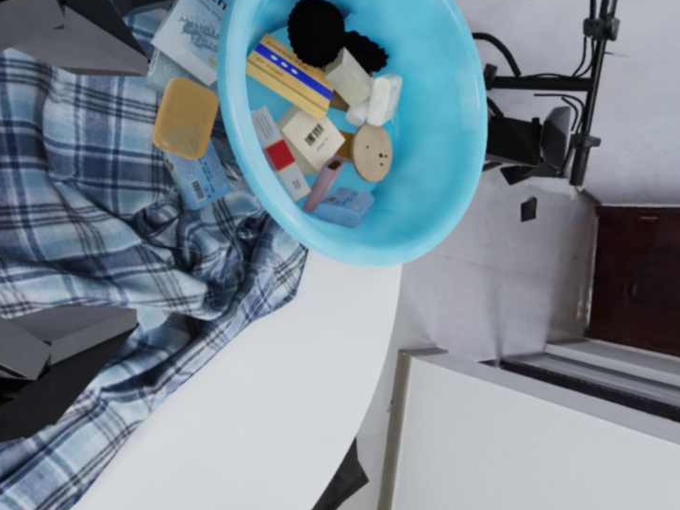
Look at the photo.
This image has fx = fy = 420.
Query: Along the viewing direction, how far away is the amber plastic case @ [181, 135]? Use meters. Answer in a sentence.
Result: The distance between the lens and the amber plastic case @ [181, 135] is 0.349 m.
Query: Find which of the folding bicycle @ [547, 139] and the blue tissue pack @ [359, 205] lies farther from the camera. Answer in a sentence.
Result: Seen from the camera, of the folding bicycle @ [547, 139] and the blue tissue pack @ [359, 205] the further one is the folding bicycle.
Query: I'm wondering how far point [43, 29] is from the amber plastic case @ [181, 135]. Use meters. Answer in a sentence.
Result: The direct distance between the amber plastic case @ [181, 135] and point [43, 29] works out to 0.264 m.
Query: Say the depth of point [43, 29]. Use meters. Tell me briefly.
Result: The distance from the camera to point [43, 29] is 0.098 m.
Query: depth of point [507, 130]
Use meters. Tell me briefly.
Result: The camera sees point [507, 130] at a depth of 1.432 m.
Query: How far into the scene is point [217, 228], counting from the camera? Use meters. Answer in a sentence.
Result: In this image, the depth of point [217, 228] is roughly 0.414 m.
